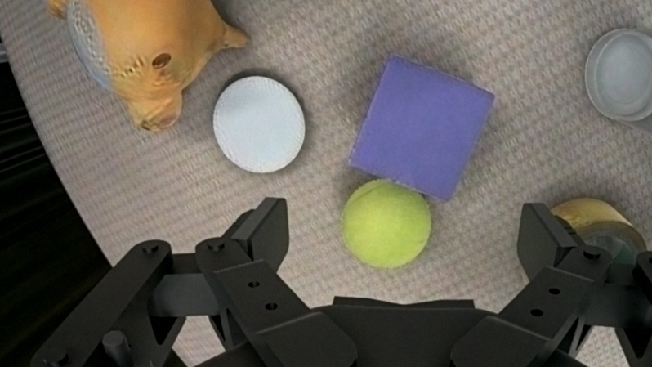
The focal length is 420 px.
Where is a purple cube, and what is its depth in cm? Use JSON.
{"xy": [432, 116], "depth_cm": 24.5}
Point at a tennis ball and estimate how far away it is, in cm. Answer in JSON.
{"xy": [390, 227], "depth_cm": 27.2}
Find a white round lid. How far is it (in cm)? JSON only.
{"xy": [247, 124], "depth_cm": 31.9}
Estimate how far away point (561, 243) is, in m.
0.106
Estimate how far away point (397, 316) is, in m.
0.079
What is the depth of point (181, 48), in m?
0.243
